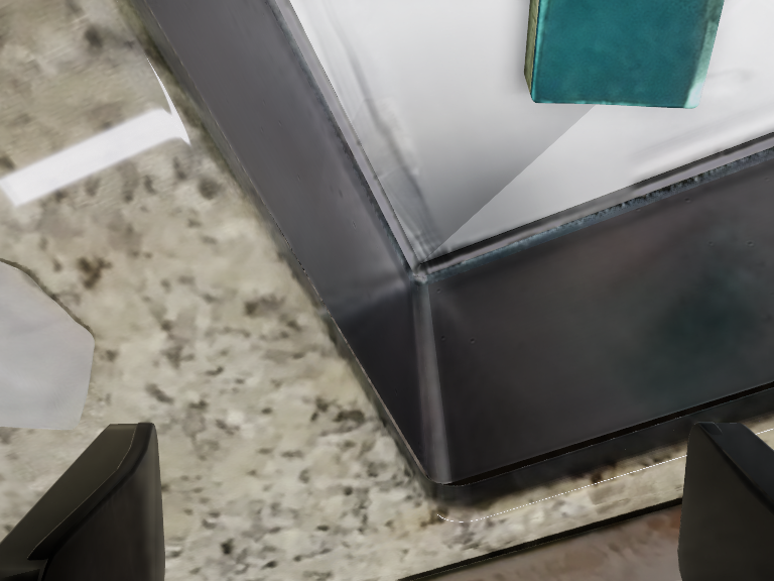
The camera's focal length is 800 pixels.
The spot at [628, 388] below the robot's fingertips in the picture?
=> no
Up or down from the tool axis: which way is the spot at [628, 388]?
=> down
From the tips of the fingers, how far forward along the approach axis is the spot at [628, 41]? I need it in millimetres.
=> approx. 250 millimetres
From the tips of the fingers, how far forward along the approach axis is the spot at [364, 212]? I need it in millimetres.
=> approx. 257 millimetres
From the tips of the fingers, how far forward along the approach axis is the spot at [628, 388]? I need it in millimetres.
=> approx. 190 millimetres
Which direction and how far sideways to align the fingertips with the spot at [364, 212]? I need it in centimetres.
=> 1.5 centimetres to the left
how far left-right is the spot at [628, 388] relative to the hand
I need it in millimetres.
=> 87 millimetres to the right
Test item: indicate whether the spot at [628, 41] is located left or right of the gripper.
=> right
